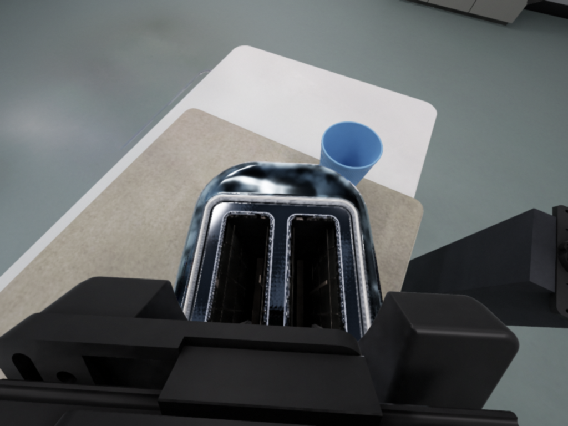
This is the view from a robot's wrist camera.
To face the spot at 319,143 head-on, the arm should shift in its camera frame up.
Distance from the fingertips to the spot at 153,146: 0.428 metres.
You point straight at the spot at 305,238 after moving 0.021 metres to the right and 0.015 metres up.
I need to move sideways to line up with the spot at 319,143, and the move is 0.066 metres to the right.
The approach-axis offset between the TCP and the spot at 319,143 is 0.411 metres.
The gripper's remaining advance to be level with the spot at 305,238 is 0.098 metres.
